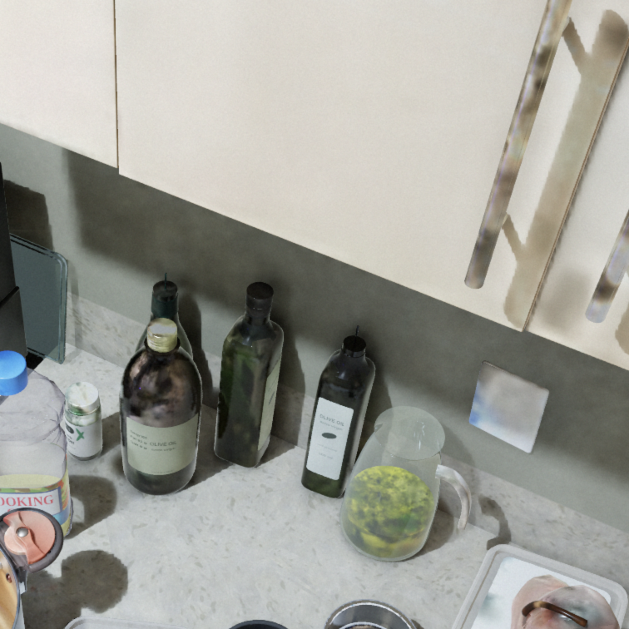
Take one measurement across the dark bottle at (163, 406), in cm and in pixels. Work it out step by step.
Real size ≈ 9.5 cm
Opposite edges: (118, 406), (201, 406)
Apparent size = 201 - 118 = 83 px
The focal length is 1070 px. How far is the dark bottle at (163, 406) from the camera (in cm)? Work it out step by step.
Depth = focal length · real size / apparent size = 1070 · 9.5 / 83 = 122.5 cm
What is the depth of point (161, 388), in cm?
118.2
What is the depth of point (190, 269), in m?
1.266
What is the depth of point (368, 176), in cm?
68.5
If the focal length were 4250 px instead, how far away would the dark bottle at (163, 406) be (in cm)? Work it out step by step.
Depth = focal length · real size / apparent size = 4250 · 9.5 / 83 = 486.4 cm
